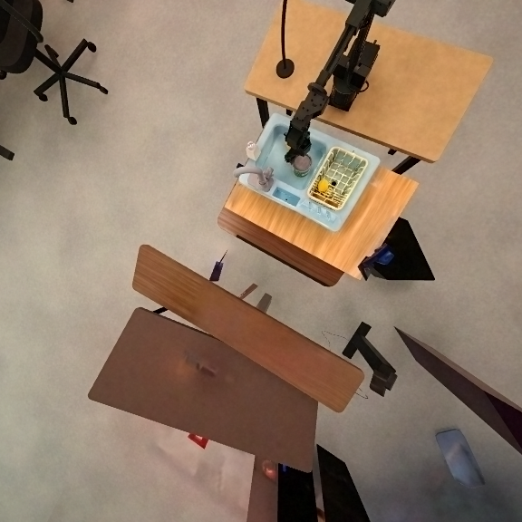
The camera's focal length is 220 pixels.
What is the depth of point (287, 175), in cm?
80.1
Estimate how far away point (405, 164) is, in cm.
94.4
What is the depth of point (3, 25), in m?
1.190
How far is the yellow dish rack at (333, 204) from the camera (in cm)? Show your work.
Real span ≈ 18.7 cm
Edge pixels: (322, 204), (351, 152)
Apparent span = sqrt((351 - 322)^2 + (204 - 152)^2) = 60 px
Depth = focal length * real span / apparent span = 220 * 18.7 / 60 = 68.6 cm
